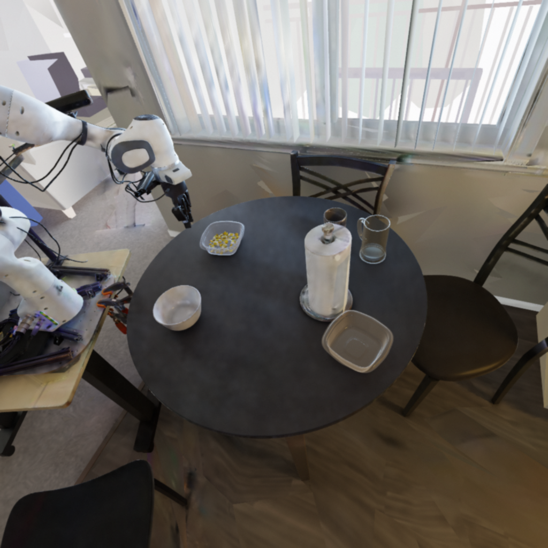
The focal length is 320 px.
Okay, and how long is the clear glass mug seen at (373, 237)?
About 0.174 m.
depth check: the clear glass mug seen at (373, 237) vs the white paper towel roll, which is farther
The clear glass mug.
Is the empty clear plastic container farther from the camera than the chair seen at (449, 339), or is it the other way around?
The chair.
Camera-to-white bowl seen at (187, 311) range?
About 1.122 m.
